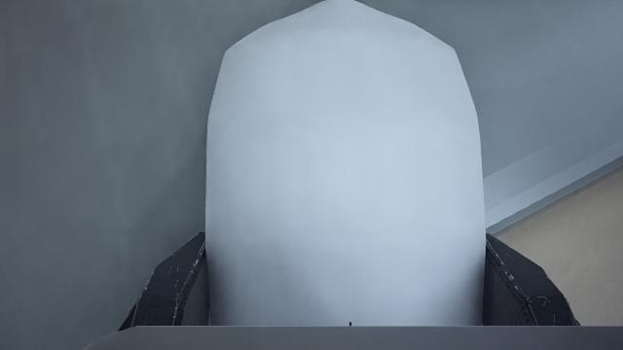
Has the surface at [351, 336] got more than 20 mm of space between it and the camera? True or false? True
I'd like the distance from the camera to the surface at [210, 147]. The surface at [210, 147] has a depth from the camera of 124 mm.
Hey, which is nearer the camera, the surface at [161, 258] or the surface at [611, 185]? Of the surface at [161, 258] and the surface at [611, 185], the shallower in depth is the surface at [161, 258].
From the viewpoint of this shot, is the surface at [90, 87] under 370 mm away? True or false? True
